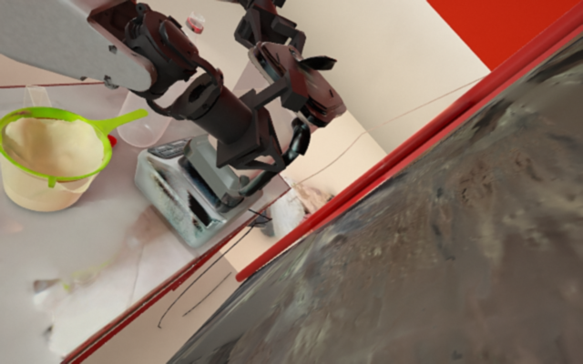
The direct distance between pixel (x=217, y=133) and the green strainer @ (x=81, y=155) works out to 324mm.
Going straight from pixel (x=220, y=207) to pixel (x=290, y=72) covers 310mm.
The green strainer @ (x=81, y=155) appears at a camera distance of 515mm.
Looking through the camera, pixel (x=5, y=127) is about 427mm away.
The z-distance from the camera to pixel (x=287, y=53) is 479mm.
